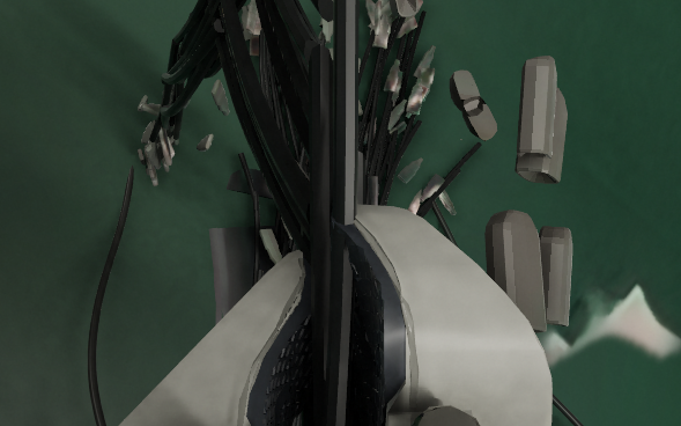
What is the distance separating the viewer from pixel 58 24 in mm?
420

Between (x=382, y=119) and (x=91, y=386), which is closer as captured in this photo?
(x=91, y=386)

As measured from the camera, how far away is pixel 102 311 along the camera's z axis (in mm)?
379

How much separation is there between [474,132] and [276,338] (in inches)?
2.14

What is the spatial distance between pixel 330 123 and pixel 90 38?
14.41 inches

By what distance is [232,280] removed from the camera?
15.96 inches

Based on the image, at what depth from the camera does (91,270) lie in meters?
0.384

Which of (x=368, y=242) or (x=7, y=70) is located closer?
(x=368, y=242)

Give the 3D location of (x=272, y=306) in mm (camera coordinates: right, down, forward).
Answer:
(-10, 14, 110)

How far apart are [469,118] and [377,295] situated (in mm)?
53

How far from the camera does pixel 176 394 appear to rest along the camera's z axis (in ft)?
0.323

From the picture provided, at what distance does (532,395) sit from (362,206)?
0.033 meters

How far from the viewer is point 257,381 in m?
0.100

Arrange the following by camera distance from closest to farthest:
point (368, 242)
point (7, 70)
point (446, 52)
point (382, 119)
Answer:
point (368, 242) < point (7, 70) < point (382, 119) < point (446, 52)

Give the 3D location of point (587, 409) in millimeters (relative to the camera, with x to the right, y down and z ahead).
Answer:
(152, 119, 456)

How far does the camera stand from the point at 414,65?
496mm

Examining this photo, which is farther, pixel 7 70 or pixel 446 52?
pixel 446 52

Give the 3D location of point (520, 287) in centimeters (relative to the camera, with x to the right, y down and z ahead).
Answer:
(2.4, 1.0, 9.9)

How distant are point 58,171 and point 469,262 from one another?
0.348 meters

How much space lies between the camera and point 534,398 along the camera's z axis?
0.088 meters

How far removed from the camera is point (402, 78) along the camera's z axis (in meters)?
0.487

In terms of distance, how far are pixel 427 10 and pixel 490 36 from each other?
5.2cm

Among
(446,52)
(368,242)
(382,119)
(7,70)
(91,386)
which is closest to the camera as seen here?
(368,242)
